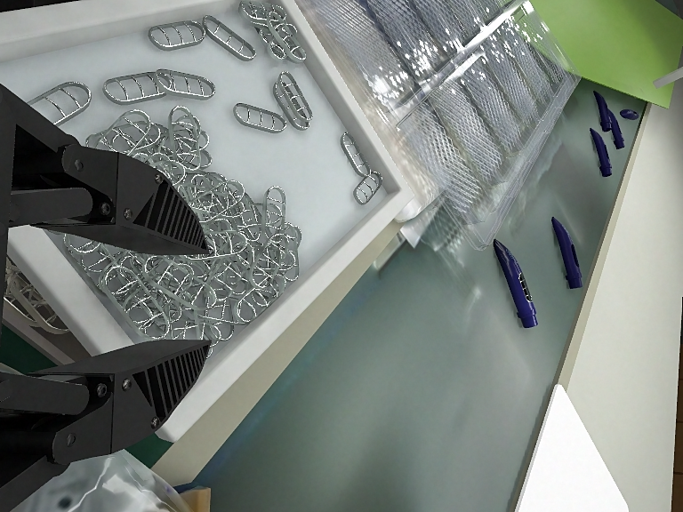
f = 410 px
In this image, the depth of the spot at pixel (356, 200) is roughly 0.447 m.
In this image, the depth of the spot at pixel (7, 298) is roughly 0.286 m.
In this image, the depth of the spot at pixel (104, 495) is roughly 0.247 m.
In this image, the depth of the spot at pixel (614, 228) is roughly 1.128 m.
